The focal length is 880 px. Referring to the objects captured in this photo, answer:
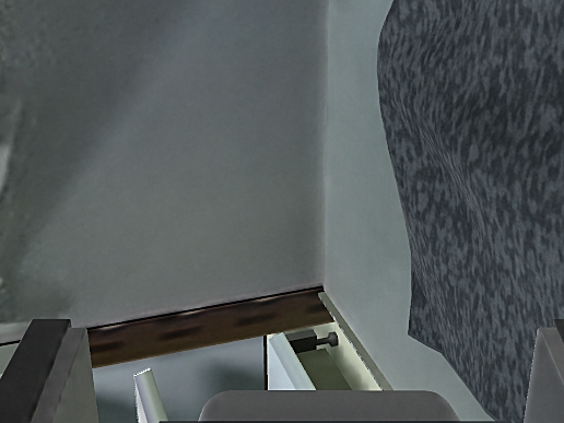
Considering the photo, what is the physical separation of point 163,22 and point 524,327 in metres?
0.27

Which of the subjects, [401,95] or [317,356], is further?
[317,356]

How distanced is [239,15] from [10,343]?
238 mm

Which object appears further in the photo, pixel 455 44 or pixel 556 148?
pixel 455 44

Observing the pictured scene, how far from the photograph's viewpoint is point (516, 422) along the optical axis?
0.34 meters

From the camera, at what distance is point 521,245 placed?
0.30 meters

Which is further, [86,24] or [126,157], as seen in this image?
[126,157]

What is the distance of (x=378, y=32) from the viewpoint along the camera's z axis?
1.453ft

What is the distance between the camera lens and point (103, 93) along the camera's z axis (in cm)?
48.6

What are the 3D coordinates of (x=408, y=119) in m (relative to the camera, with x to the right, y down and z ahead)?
(0.051, -0.037, 0.355)

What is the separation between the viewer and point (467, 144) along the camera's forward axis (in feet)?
1.03

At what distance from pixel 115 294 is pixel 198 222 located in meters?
0.07

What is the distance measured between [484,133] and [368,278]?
0.21 m

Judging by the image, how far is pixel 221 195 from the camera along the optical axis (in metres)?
0.54

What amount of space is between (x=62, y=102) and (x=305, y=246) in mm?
181

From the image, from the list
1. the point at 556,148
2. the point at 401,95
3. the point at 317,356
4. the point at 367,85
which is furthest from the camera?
the point at 317,356

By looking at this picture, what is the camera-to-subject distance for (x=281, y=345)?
6.530ft

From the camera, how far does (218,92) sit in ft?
1.66

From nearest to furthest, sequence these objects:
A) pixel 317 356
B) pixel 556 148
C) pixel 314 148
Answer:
1. pixel 556 148
2. pixel 314 148
3. pixel 317 356

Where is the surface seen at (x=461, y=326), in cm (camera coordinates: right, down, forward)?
(7.4, 4.7, 36.1)

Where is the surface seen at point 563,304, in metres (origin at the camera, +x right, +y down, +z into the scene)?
(0.094, 0.031, 0.292)

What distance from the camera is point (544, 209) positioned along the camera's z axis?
28.7cm

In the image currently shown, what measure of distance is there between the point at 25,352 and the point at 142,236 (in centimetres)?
39.0
